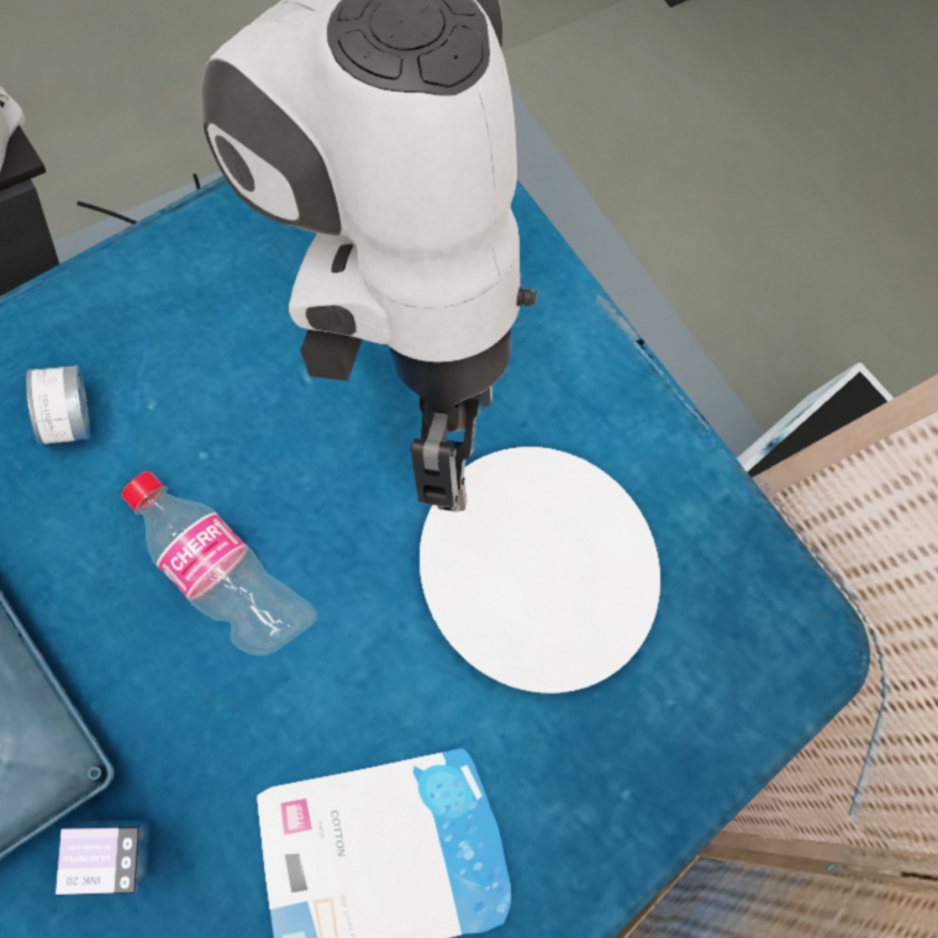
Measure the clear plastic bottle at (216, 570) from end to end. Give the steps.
Physical span ≈ 15.6 cm
Endpoints: (143, 499), (289, 641)
Span in the image = √((289 − 143)² + (641 − 499)²) = 204 px
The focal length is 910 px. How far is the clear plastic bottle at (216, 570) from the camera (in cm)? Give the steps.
Depth = focal length × physical span / span in the image = 910 × 15.6 / 204 = 69.6 cm
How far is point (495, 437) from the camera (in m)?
0.804
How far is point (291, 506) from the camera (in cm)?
75.3
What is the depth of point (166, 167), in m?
1.617
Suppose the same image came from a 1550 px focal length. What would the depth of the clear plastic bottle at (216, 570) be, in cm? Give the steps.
Depth = focal length × physical span / span in the image = 1550 × 15.6 / 204 = 118.5 cm
